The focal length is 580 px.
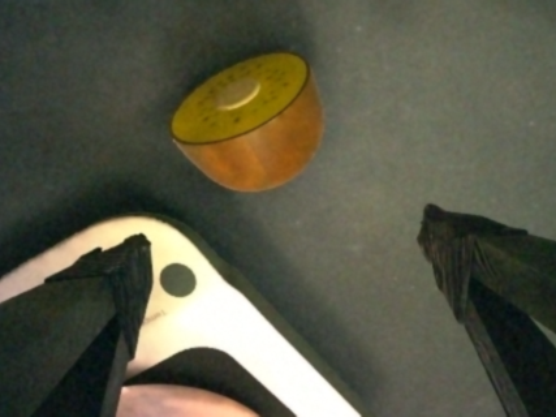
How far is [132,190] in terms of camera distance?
0.212 m

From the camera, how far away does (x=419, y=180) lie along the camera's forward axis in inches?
8.55

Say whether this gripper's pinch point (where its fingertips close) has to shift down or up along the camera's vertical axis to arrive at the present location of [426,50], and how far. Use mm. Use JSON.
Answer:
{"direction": "up", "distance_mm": 58}

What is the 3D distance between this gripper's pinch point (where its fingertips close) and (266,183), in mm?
21

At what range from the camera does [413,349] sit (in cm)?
27.1

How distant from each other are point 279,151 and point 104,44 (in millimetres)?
68

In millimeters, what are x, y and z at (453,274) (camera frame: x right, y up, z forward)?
(41, -15, 133)

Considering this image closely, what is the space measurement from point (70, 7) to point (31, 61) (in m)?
0.022

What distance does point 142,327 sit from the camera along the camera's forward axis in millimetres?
204

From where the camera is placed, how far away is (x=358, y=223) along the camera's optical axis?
0.744 ft

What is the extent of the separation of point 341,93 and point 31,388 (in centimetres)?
14.0

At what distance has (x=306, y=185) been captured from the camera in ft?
0.706

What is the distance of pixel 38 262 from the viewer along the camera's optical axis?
0.656 ft

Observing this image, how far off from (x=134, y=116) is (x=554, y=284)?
0.145m

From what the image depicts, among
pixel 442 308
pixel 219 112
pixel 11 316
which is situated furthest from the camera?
pixel 442 308

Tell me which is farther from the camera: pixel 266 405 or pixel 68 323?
pixel 266 405

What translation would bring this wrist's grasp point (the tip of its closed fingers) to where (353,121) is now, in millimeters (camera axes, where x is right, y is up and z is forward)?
(24, 36, 50)

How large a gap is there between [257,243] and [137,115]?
0.068m

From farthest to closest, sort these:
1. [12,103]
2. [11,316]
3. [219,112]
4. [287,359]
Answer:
1. [287,359]
2. [12,103]
3. [219,112]
4. [11,316]

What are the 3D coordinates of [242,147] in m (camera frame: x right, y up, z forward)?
(-0.009, 0.016, 0.156)

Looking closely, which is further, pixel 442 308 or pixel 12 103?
pixel 442 308

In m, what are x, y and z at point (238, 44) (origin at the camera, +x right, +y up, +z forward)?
(-0.012, 0.052, 0.184)

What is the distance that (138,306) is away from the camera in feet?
0.439

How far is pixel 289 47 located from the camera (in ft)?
0.608

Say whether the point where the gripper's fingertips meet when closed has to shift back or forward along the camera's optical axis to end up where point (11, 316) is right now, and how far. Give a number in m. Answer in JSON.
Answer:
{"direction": "back", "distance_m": 0.053}

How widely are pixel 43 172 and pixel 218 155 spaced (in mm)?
80

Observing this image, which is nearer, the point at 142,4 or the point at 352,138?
the point at 142,4
